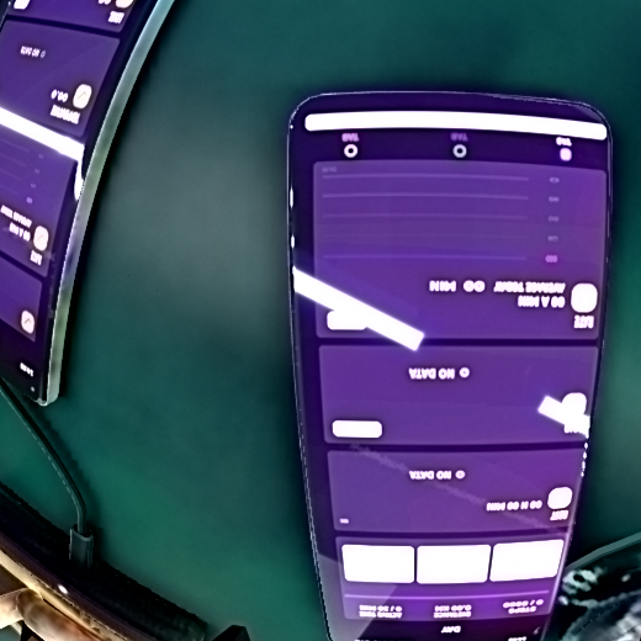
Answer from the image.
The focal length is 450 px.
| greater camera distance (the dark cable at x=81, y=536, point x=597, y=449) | the dark cable at x=81, y=536 |
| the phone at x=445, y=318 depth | 98 mm |
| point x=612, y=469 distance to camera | 107 mm |
